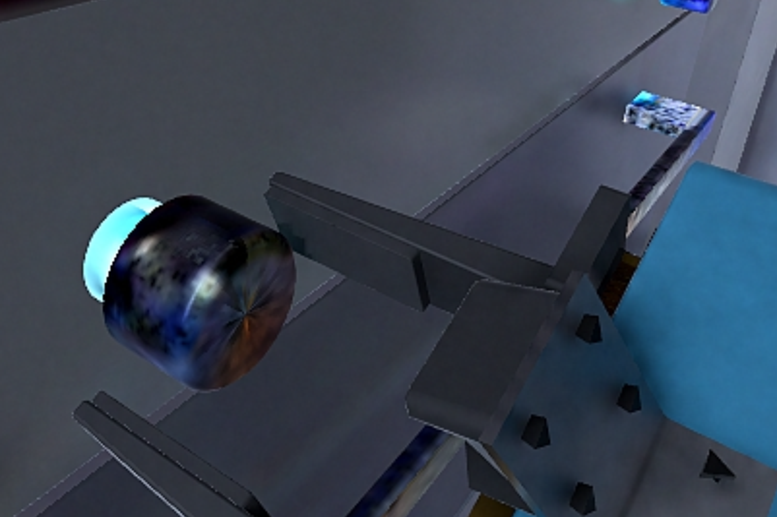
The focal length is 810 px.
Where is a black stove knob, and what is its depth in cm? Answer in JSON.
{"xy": [154, 279], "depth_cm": 17.1}
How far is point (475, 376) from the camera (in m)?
0.11
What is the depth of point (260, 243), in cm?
17.8
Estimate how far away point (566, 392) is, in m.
0.11
